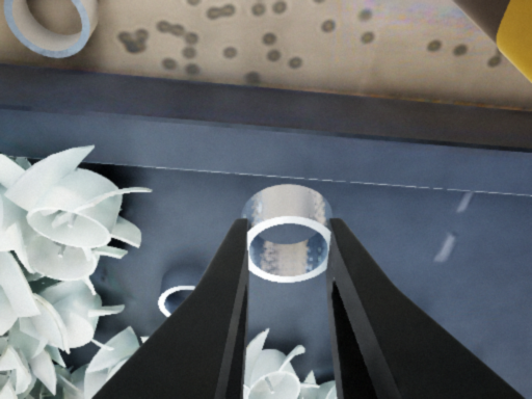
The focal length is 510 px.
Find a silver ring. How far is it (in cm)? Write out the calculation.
Pixel: (284, 270)
Endpoints: (283, 184), (295, 281)
Size in pixels = sqrt((295 - 283)^2 + (281 - 184)^2) = 98 px
Physical size ≈ 2.6 cm
Depth = focal length * physical size / size in pixels = 510 * 2.6 / 98 = 13.5 cm
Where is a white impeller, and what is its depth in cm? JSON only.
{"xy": [99, 193], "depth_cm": 15.8}
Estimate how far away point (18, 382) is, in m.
0.192
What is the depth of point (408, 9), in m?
0.157
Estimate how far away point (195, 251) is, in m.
0.202
